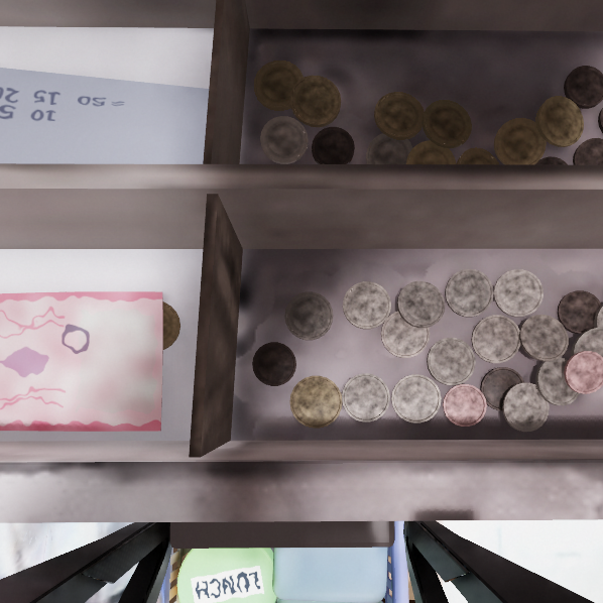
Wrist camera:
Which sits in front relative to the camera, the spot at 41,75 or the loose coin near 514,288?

It looks like the loose coin near 514,288 is nearer.

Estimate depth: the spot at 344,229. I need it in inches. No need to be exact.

Its depth is about 7 in.

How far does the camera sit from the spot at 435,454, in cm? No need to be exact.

12 cm from the camera.

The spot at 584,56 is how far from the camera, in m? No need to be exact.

The spot at 584,56 sits about 0.22 m away.

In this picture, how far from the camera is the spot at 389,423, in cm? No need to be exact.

Estimated at 17 cm.

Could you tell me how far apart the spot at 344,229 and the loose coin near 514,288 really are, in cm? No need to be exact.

That's roughly 9 cm.

